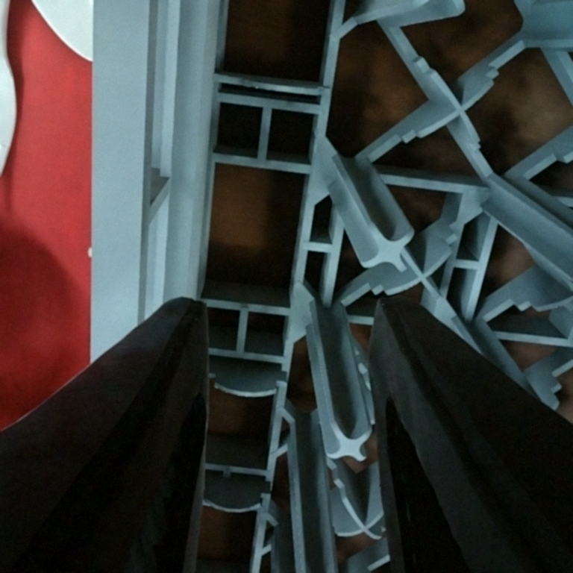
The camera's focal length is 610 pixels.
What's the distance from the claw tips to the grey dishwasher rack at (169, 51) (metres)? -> 0.093
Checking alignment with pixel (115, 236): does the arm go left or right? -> left
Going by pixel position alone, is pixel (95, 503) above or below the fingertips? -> Below.
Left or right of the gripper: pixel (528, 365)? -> right
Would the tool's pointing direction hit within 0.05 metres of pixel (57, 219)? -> No.
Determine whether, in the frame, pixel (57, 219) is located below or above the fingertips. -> Above.
